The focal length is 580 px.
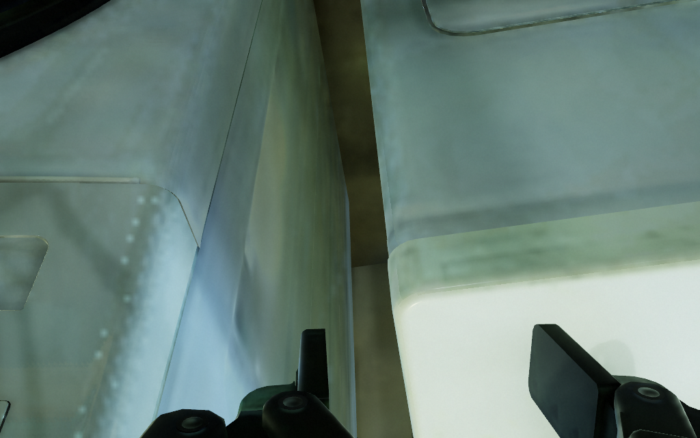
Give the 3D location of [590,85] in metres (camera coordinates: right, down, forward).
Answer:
(0.118, -0.066, 0.287)

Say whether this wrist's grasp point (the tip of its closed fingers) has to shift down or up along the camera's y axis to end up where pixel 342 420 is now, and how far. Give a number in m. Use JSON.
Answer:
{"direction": "down", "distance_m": 0.218}

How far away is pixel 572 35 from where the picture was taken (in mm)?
328

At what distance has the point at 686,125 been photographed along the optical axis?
0.252 m

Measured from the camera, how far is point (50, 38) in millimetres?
341

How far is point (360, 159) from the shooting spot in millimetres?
1264

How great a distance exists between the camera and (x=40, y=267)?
0.707 ft

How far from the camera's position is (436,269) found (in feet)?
0.695

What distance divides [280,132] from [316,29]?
54.4 centimetres

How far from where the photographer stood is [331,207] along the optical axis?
90.6 centimetres

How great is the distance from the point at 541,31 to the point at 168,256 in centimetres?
24.4

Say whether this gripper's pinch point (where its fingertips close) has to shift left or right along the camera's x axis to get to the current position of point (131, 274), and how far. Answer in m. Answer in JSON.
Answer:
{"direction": "left", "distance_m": 0.102}

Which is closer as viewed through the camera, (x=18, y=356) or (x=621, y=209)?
(x=18, y=356)

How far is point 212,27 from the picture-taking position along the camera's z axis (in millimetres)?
356

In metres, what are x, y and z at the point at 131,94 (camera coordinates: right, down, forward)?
(-0.111, -0.063, 0.296)

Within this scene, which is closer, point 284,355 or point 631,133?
point 631,133

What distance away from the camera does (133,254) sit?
8.70 inches

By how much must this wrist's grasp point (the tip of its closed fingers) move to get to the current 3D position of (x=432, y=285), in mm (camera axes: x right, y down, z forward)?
(8, -14, 42)

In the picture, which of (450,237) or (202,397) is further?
(202,397)

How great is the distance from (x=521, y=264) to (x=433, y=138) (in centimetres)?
8.9

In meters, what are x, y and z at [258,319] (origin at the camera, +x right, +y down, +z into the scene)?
(-0.059, 0.065, 0.374)

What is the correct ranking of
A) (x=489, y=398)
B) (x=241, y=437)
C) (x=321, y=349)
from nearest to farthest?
1. (x=241, y=437)
2. (x=321, y=349)
3. (x=489, y=398)

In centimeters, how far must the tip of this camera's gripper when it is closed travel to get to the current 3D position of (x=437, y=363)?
7.1

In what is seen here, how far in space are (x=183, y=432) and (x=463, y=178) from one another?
0.572 feet

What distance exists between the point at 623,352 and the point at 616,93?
124 mm

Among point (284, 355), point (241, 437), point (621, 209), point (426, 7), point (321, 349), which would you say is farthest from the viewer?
point (284, 355)

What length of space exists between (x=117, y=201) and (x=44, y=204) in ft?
0.096
